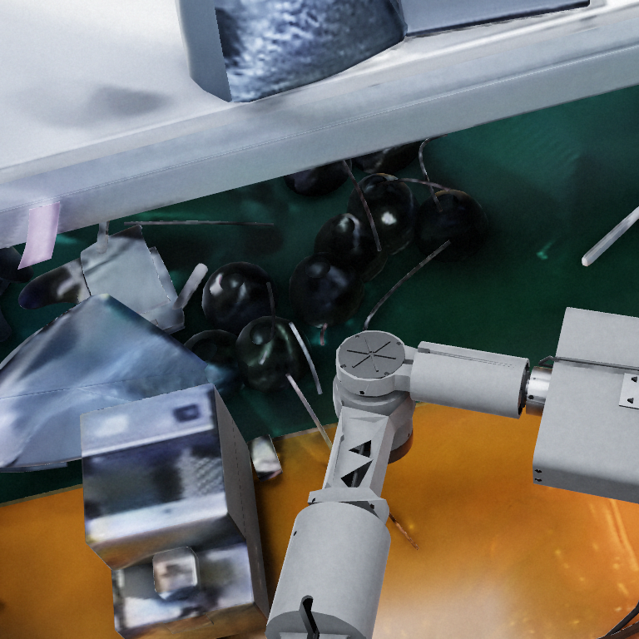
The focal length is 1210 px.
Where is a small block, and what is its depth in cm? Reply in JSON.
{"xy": [266, 454], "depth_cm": 117.0}
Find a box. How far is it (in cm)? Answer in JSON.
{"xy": [160, 494], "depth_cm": 102.6}
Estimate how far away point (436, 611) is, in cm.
106.5
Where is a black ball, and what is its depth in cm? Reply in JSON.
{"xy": [338, 233], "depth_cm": 126.6}
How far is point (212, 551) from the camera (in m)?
1.060
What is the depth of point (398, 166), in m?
1.346
